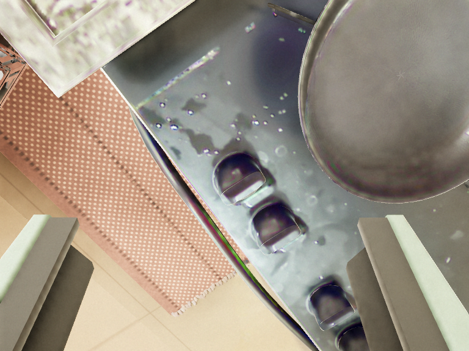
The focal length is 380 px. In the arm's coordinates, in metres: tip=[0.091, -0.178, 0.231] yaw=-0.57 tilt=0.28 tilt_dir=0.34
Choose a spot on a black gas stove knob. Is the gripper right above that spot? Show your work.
Black gas stove knob: at (339, 308)
Spot straight below the gripper: (184, 88)
Gap right in the picture ≈ 0.148 m
Gap up in the picture ≈ -0.226 m
Picture right, in the arm's axes = (cos(yaw), sin(yaw)) = (cos(-0.57), sin(-0.57)) = (0.842, -0.540)
Picture up, in the arm's axes = (-sin(yaw), cos(yaw)) = (0.540, 0.842)
Move = gap right × picture right + gap up × picture up = 0.148 × (0.842, -0.540) + (-0.226) × (0.540, 0.842) = (0.003, -0.270) m
Goal = tip + move = (0.091, -0.178) + (0.003, -0.270) = (0.094, -0.448) m
Length of the move = √(0.003² + (-0.270)²) = 0.270 m
Lined up (within 0.02 m)? 0.270 ≥ 0.02, so no
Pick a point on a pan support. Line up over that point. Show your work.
Pan support: at (295, 16)
Spot straight below the gripper: (184, 88)
Gap right in the picture ≈ 0.075 m
Gap up in the picture ≈ 0.053 m
Picture right, in the arm's axes = (cos(yaw), sin(yaw)) = (cos(-0.57), sin(-0.57)) = (0.842, -0.540)
Picture up, in the arm's axes = (-sin(yaw), cos(yaw)) = (0.540, 0.842)
Move = gap right × picture right + gap up × picture up = 0.075 × (0.842, -0.540) + 0.053 × (0.540, 0.842) = (0.092, 0.004) m
Goal = tip + move = (0.091, -0.178) + (0.092, 0.004) = (0.183, -0.174) m
Length of the move = √(0.092² + 0.004²) = 0.092 m
Lined up to begin with (within 0.02 m)? 0.092 ≥ 0.02, so no
